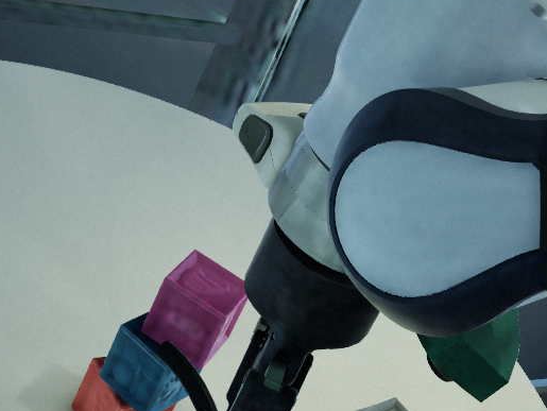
Between the magenta cube @ (198, 321) and the point at (509, 80), how far is it in inches? 16.3 inches
How far is the point at (58, 133) from where the picture was taken in inches? 52.6 inches
distance the point at (177, 234) and the point at (78, 372)
In inches, please. 10.1 inches
If I'm looking through this camera, how far away is the magenta cube @ (198, 321) in inches? 36.5 inches
How far away from the viewer does the point at (509, 80) sit in inches? 22.6 inches
Quick one: depth of the point at (402, 97) in inches? 19.7 inches
Compare the depth of the point at (507, 44) and the point at (177, 234); which is closer to the camera? the point at (507, 44)
